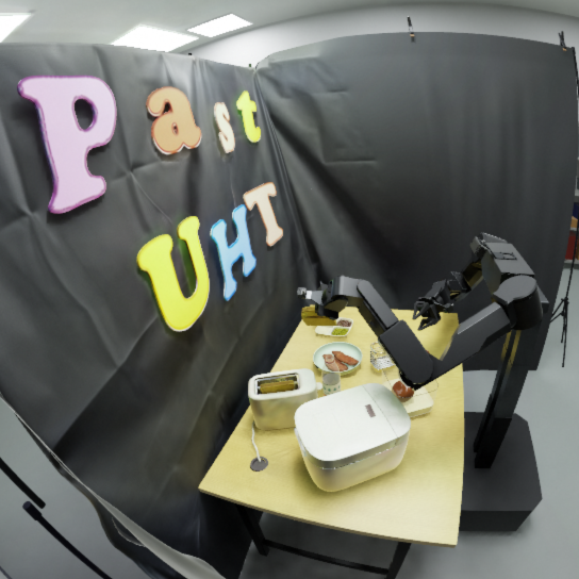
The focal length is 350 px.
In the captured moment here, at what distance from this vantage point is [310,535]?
138.6 centimetres

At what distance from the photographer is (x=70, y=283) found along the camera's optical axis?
1.987 feet

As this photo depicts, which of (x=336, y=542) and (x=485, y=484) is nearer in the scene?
(x=485, y=484)

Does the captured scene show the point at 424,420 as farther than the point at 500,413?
No

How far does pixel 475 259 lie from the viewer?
120.2cm

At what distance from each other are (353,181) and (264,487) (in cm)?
162.6

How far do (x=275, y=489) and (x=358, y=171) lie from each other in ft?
5.411

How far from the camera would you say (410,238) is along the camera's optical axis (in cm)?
199.0

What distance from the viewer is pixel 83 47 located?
0.614m

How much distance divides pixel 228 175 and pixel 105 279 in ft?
2.747

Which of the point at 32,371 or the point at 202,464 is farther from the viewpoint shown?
the point at 202,464

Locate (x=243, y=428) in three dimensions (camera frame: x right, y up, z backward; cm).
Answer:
(-16.0, -49.3, -117.0)

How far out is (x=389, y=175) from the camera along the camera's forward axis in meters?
1.873

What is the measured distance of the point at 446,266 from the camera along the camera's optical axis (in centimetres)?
200.0

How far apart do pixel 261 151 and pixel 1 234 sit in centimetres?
142.1

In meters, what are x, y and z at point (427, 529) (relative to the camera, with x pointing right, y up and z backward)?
(0.388, -0.618, -0.729)

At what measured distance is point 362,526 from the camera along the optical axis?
0.776m
